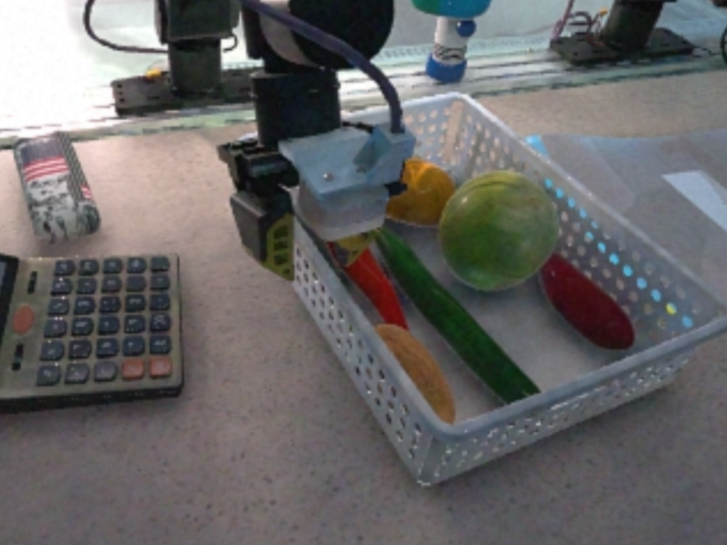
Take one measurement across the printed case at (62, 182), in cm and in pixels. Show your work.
True size ≈ 5.8 cm
Edges: (23, 193), (85, 177)
Size in pixels = √((85 − 23)² + (193 − 177)²) = 64 px
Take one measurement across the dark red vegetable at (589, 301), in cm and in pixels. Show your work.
True size ≈ 3.9 cm
Edges: (570, 324), (602, 287)
Size in pixels = √((602 − 570)² + (324 − 287)²) = 49 px
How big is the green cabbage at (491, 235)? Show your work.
True size ≈ 9.8 cm
Edges: (453, 274), (540, 187)
Size in pixels = √((540 − 453)² + (274 − 187)²) = 123 px
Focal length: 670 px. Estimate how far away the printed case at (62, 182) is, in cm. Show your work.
Distance from the camera = focal length × true size ÷ size in pixels = 670 × 5.8 ÷ 64 = 60.7 cm
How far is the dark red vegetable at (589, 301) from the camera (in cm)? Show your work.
Distance from the camera = focal length × true size ÷ size in pixels = 670 × 3.9 ÷ 49 = 53.3 cm
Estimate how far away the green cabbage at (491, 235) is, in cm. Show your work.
Distance from the camera = focal length × true size ÷ size in pixels = 670 × 9.8 ÷ 123 = 53.4 cm
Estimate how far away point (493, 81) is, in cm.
87.8
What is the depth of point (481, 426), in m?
0.379
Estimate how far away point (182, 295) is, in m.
0.567
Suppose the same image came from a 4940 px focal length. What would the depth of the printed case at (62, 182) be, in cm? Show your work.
Distance from the camera = focal length × true size ÷ size in pixels = 4940 × 5.8 ÷ 64 = 447.7 cm
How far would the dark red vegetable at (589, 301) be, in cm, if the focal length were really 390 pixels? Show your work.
Distance from the camera = focal length × true size ÷ size in pixels = 390 × 3.9 ÷ 49 = 31.0 cm
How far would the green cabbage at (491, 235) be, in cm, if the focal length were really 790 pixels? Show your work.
Distance from the camera = focal length × true size ÷ size in pixels = 790 × 9.8 ÷ 123 = 62.9 cm
